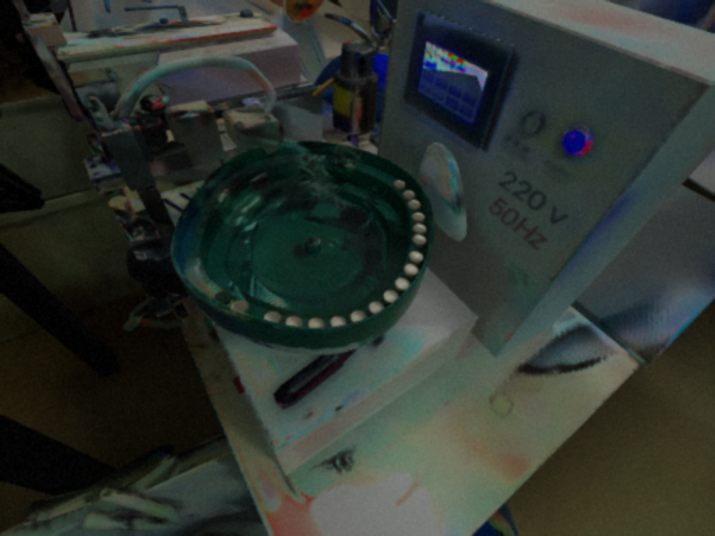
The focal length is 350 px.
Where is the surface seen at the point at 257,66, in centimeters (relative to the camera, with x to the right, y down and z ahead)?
(-16.0, -32.2, 56.6)

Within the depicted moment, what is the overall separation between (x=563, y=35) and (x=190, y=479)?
716mm

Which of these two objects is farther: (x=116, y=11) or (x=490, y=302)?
(x=116, y=11)

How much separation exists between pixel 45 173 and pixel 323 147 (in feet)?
5.637

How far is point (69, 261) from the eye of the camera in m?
1.210

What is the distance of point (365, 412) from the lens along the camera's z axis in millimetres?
437

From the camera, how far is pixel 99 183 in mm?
564

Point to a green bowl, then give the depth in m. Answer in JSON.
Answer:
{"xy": [261, 243], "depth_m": 0.425}

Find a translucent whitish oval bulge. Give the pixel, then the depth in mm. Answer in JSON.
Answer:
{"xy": [443, 180], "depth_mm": 408}

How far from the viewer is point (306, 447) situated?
15.28 inches

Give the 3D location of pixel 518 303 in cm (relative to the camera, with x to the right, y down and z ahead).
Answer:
(20.9, 4.6, 45.8)

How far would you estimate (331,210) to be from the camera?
47.2 cm

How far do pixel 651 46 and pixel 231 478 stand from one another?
2.572 ft

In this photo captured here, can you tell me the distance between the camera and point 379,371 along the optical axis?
0.389 meters

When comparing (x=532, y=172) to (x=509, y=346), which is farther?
(x=509, y=346)

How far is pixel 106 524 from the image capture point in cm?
48.2

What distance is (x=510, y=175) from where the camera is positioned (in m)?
0.393

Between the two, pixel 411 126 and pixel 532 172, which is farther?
pixel 411 126

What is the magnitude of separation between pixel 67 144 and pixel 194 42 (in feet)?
4.833
